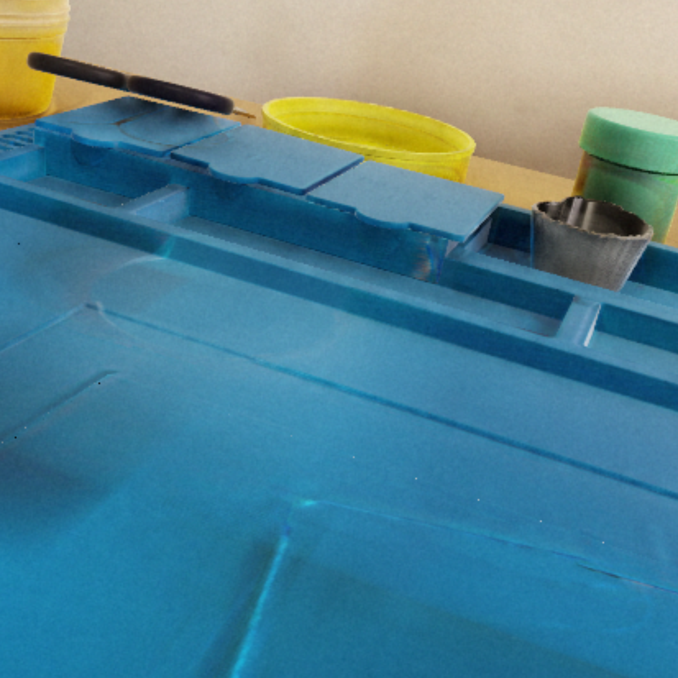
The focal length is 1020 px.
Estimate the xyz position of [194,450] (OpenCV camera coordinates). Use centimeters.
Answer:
(-2.4, 1.8, 16.6)

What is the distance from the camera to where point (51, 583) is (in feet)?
0.43

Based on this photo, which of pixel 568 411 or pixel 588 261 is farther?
pixel 588 261

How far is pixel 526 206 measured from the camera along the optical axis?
1.154 feet

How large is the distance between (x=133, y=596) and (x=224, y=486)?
30 mm

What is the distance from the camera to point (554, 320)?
251 millimetres

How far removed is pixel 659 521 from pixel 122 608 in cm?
9.2

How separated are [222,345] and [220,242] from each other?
4.5 centimetres

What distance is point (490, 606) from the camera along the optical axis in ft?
0.47

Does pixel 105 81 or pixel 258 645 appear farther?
pixel 105 81

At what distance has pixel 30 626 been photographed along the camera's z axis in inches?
4.82

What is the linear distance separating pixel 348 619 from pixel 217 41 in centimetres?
35.2

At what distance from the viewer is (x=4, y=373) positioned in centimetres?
18.0

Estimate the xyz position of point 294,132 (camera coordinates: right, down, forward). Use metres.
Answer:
(-0.014, -0.065, 0.326)

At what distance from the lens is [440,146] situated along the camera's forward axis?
0.38 m

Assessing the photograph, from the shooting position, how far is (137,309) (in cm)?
21.3
